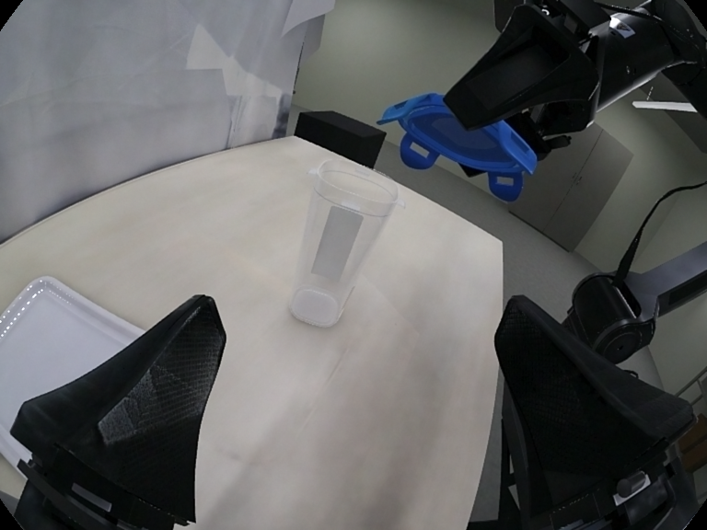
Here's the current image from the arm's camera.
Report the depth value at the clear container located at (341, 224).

about 0.233 metres

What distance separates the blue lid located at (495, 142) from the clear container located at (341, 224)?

about 0.132 metres

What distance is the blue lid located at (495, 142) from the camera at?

about 0.146 metres

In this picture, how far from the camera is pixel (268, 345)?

about 0.284 metres

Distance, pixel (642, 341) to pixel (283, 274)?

about 0.429 metres

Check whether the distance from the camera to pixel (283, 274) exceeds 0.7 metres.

no

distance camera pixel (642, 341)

about 0.184 metres

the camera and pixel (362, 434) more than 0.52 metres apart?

no

